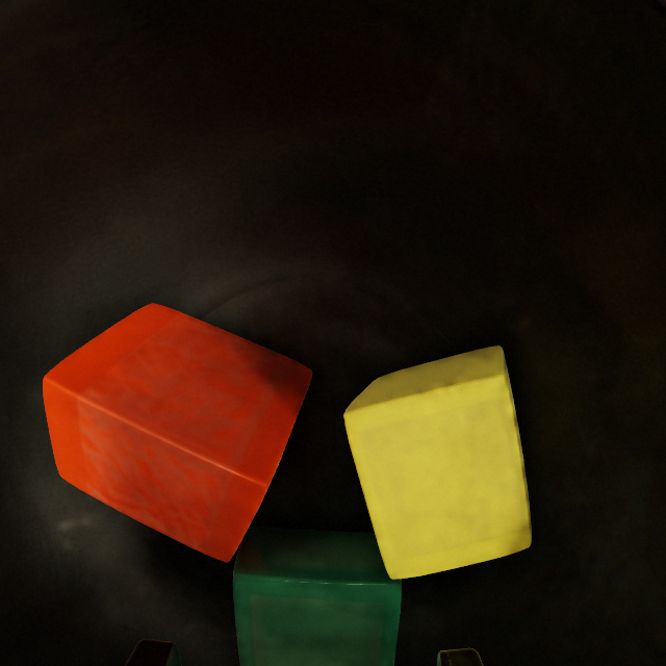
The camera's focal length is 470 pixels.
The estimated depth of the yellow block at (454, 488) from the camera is 2.9 inches.
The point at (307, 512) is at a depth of 4.1 inches.
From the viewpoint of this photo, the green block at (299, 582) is 3.2 inches away.
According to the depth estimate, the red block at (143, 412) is 2.6 inches from the camera.
